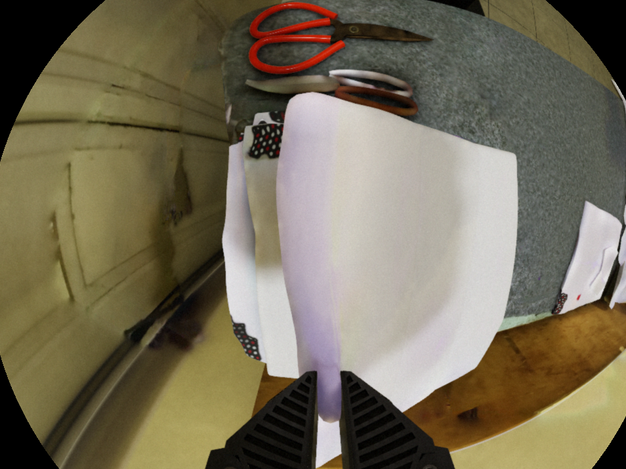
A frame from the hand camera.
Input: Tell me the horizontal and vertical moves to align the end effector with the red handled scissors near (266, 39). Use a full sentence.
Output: In the wrist camera view, aligning the jaws with the red handled scissors near (266, 39) takes a move of 7.0 cm left and 27.8 cm up.
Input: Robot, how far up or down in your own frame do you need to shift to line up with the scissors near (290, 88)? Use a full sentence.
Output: Measured in the wrist cam image, the scissors near (290, 88)'s vertical distance from the end effector's aim line is 20.2 cm up.
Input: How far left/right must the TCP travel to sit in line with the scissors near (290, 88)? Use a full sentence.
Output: The left-right offset of the scissors near (290, 88) with respect to the end effector is 3.8 cm left.
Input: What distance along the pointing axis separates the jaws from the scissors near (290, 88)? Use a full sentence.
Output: In the gripper's forward direction, the gap from the tips to the scissors near (290, 88) measures 16.6 cm.
